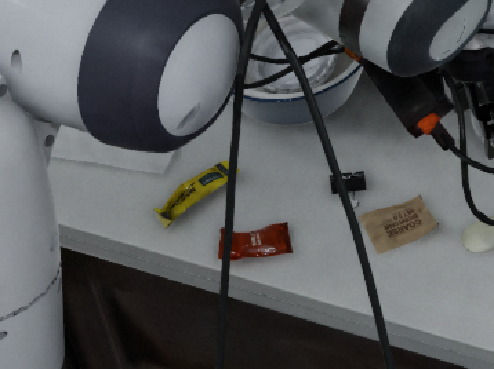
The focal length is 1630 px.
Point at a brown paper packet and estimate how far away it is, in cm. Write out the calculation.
Location: (389, 233)
Endpoints: (368, 235), (429, 211)
Apparent size = sqrt((429 - 368)**2 + (235 - 211)**2) = 66 px
Physical size ~ 6.0 cm
Depth = focal length * physical size / apparent size = 1630 * 6.0 / 66 = 148.2 cm
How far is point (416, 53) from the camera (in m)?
1.199
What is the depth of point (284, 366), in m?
1.604
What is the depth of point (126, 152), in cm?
158.1
